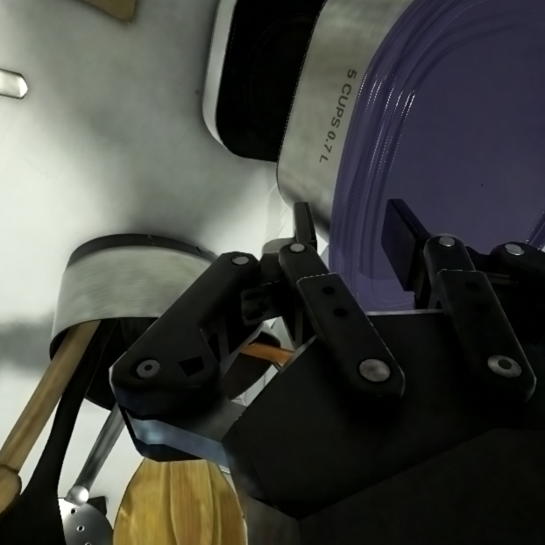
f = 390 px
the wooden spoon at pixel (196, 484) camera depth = 328 mm
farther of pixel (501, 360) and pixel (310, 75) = Pixel (310, 75)
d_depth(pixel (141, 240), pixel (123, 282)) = 75 mm
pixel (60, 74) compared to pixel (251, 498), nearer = Pixel (251, 498)
